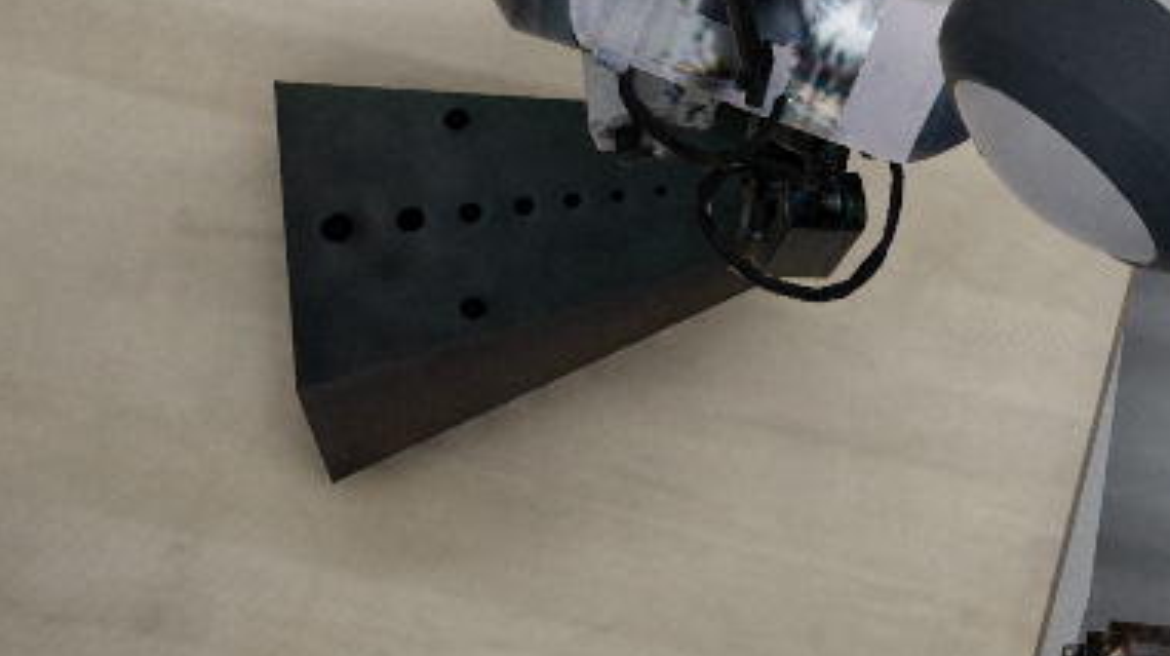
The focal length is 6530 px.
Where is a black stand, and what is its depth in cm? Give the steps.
Pixel: (494, 214)
Edges: (425, 89), (543, 384)
Span in pixels = √((543 − 425)² + (384 − 89)²) = 318 px
True span ≈ 11.8 cm
Depth = focal length × true span / span in pixels = 6530 × 11.8 / 318 = 242.3 cm
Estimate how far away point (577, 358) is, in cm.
233.7
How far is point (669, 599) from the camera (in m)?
2.328
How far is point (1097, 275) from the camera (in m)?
2.394
